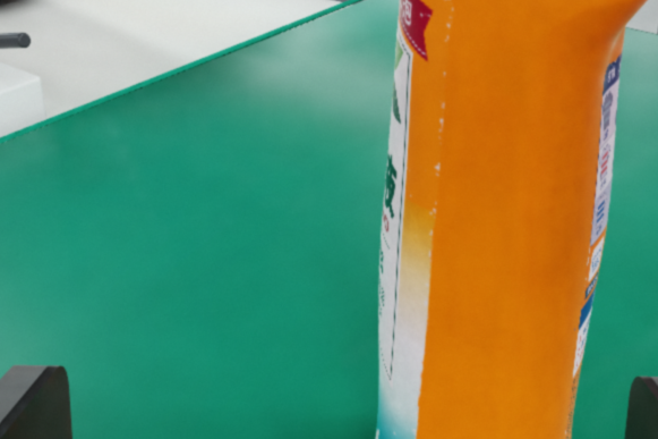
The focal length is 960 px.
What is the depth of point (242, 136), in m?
0.65
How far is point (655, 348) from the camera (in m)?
0.46
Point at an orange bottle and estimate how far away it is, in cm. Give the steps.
Pixel: (501, 283)
Opposite edges: (380, 234), (603, 247)
Size in pixels = sqrt((603 - 380)**2 + (247 - 234)**2) = 223 px
Physical size ~ 6.6 cm
Depth = focal length * physical size / size in pixels = 960 * 6.6 / 223 = 28.4 cm
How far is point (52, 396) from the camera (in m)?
0.14
